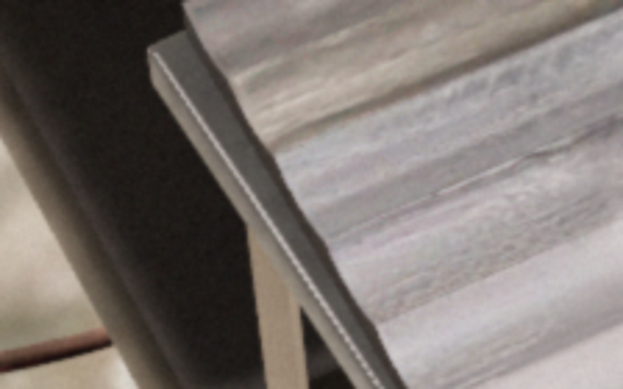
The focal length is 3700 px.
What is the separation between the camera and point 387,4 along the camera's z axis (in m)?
2.053

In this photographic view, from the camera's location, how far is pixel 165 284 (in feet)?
8.441

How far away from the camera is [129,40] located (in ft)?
8.862

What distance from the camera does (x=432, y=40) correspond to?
2.042 m

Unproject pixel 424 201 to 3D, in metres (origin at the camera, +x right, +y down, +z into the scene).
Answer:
(0.060, 0.004, 1.969)

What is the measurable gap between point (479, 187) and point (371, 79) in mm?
98

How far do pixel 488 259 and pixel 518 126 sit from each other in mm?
91

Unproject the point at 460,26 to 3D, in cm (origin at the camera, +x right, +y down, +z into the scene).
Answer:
(8.2, -9.3, 204.6)

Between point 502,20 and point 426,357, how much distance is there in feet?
0.741

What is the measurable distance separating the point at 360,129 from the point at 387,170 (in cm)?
2.9

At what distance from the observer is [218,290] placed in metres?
2.567

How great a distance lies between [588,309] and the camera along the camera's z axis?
1.931 m

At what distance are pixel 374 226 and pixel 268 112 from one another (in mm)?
101

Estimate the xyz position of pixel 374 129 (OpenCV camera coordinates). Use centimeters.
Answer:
(3.4, -3.5, 200.2)

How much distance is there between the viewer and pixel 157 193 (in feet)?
8.592

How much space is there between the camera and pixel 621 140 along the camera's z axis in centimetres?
199.1

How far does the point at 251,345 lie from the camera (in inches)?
99.92

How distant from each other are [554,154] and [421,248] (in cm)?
9.2
